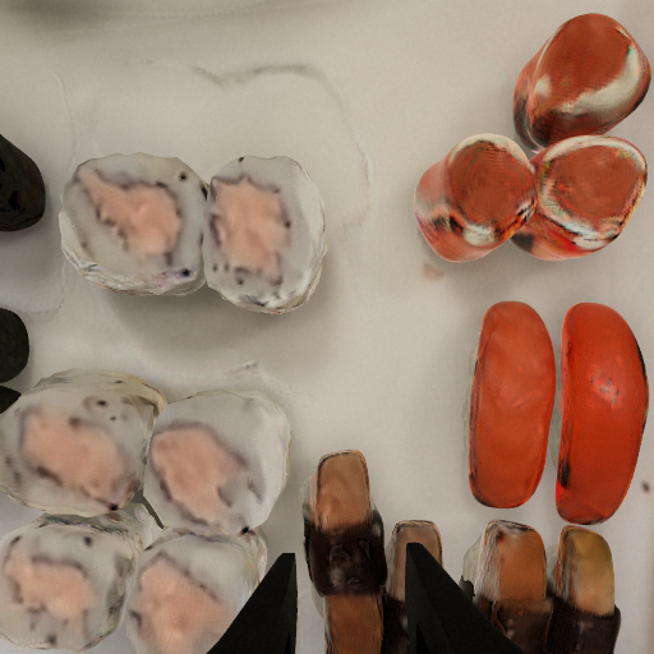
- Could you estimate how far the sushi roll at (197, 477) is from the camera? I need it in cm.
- approx. 14.1cm
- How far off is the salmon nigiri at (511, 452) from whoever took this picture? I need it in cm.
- approx. 15.0cm
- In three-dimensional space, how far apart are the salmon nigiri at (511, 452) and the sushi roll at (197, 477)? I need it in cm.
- approx. 9.2cm
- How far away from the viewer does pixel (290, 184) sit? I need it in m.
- approx. 0.141m
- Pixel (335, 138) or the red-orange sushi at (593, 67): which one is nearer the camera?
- the red-orange sushi at (593, 67)
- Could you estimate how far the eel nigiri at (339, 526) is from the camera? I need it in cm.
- approx. 15.0cm
